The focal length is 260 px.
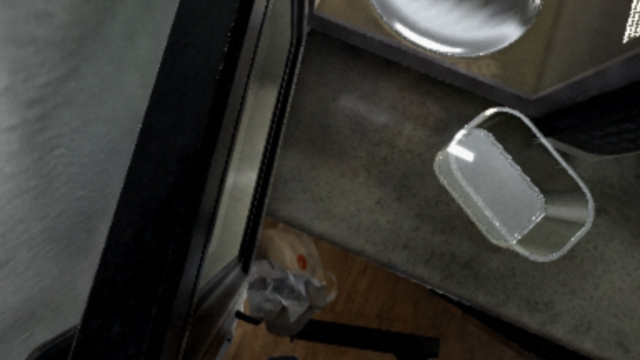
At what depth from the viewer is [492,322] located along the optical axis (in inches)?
34.82

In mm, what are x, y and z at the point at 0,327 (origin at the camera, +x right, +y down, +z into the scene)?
(-213, 98, 161)

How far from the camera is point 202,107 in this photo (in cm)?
9.7

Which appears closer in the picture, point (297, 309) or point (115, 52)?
point (115, 52)

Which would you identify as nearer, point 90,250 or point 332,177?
point 90,250

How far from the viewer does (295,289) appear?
90.9cm

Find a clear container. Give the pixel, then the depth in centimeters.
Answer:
[517,165], 41.3 centimeters

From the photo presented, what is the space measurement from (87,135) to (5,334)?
148 millimetres

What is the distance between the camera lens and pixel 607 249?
1.378 feet

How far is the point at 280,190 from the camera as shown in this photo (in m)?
0.373

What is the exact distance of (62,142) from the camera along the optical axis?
14.9 cm

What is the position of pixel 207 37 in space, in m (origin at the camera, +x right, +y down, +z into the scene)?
(-0.046, -0.057, 0.099)

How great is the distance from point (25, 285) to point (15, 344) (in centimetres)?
5.4

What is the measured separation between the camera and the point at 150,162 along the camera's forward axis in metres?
0.093

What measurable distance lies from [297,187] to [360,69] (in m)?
0.208

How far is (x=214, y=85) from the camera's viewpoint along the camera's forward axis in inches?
3.86

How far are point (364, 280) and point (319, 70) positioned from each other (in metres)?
1.069
